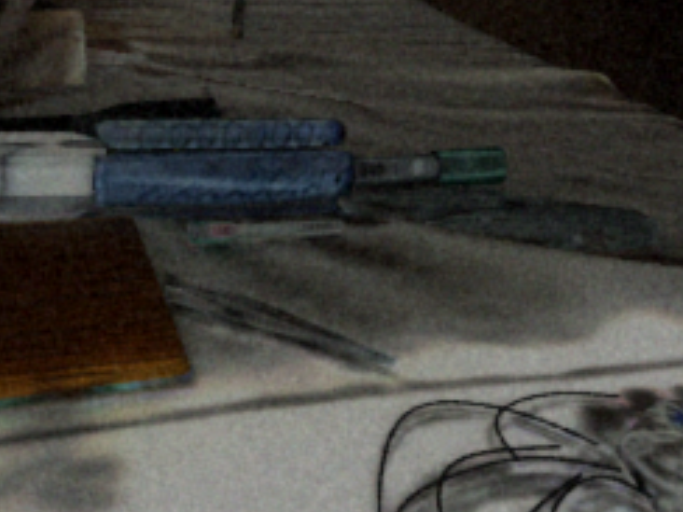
Is the surface at (88, 230) at a shallower depth than the flat orange-brown rectangular slab at (32, 331)? No.
Can you tell how far the blue handled pliers at (174, 166) is from the camera? I need it in centimeters. A rough figure will do. 38
distance from camera to the surface at (68, 174)? I need it in centimeters. A rough figure will do. 37
